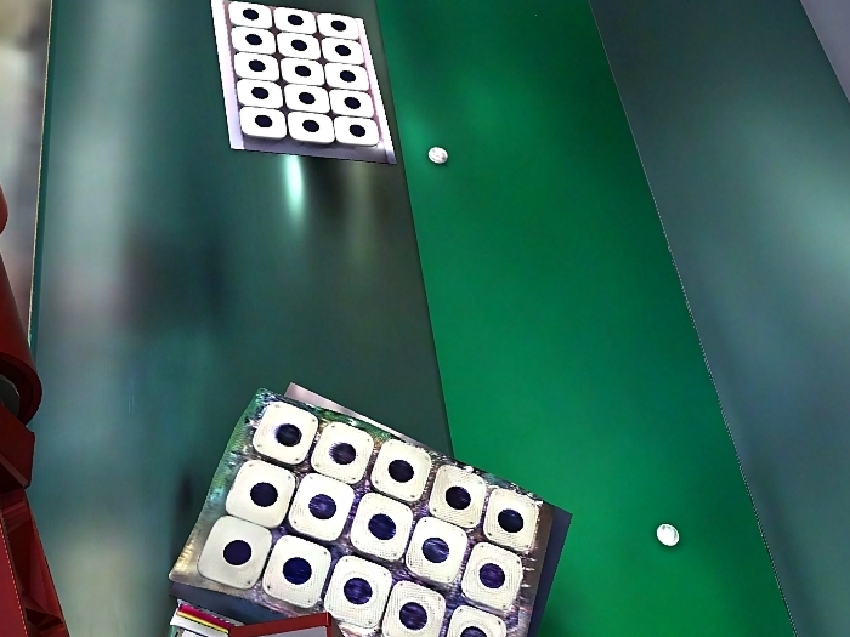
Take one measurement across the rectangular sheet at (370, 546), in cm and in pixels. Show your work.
Real size ≈ 22.9 cm
Opposite edges: (210, 486), (532, 608)
Apparent size = √((532 − 210)² + (608 − 486)²) = 344 px
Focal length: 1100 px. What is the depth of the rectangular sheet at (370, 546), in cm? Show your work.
Distance from the camera = focal length × real size / apparent size = 1100 × 22.9 / 344 = 73.2 cm
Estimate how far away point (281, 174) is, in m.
1.080
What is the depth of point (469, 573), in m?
0.725
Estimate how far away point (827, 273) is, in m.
1.245
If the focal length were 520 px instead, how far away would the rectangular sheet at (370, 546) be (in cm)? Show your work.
Distance from the camera = focal length × real size / apparent size = 520 × 22.9 / 344 = 34.6 cm
